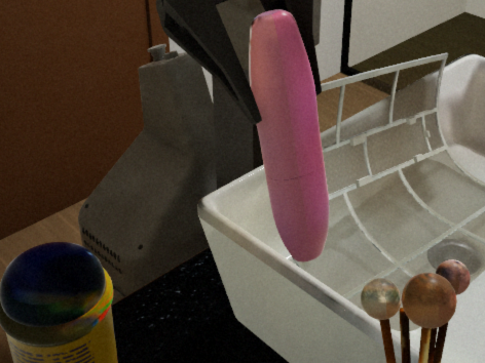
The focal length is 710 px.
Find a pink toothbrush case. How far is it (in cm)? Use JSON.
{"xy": [281, 133], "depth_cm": 37.6}
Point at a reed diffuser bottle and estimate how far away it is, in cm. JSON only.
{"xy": [378, 301], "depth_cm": 31.5}
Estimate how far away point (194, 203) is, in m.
1.438
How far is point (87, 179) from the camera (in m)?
2.060
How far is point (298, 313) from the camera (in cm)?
55.7
